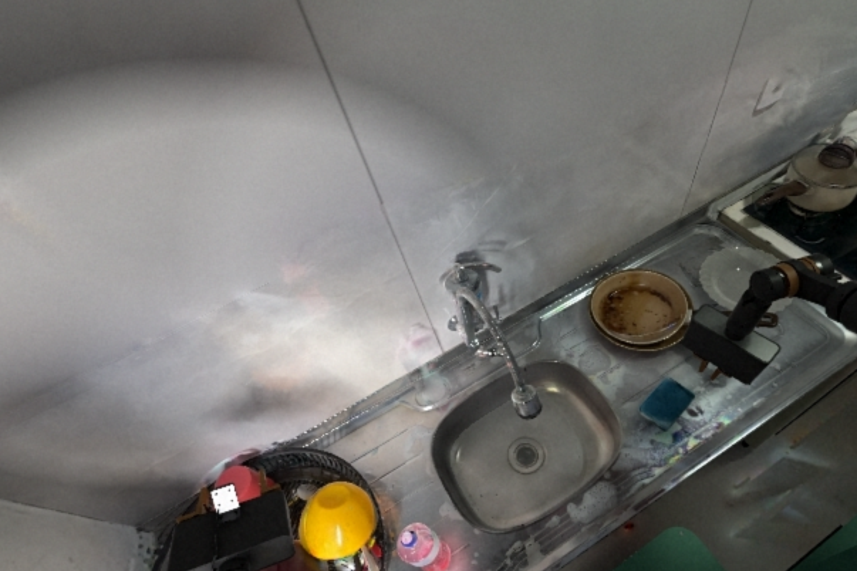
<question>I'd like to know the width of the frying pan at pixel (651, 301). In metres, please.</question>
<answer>0.214 m</answer>
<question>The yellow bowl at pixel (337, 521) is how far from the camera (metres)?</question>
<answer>0.799 m</answer>
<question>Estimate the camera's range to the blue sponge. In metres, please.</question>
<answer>0.935 m</answer>
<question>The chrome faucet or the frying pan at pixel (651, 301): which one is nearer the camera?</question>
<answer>The chrome faucet</answer>
